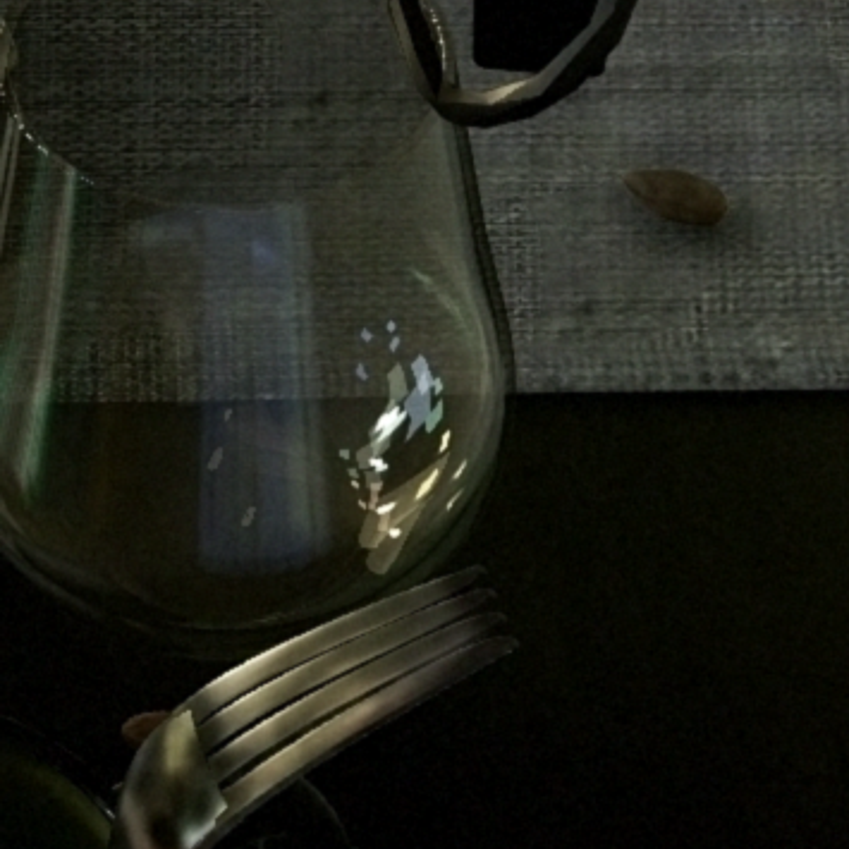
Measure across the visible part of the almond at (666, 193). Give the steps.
Physical size ≈ 1.9 cm
Opposite edges: (621, 182), (729, 209)
Apparent size = √((729 - 621)² + (209 - 182)²) = 111 px
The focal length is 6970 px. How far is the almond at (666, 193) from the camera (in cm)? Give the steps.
Depth = focal length · physical size / apparent size = 6970 · 1.9 / 111 = 119.3 cm
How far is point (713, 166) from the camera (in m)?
1.195
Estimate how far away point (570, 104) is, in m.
1.204
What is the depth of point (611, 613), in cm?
111.9
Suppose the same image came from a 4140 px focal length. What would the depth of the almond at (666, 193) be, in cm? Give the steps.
Depth = focal length · physical size / apparent size = 4140 · 1.9 / 111 = 70.9 cm
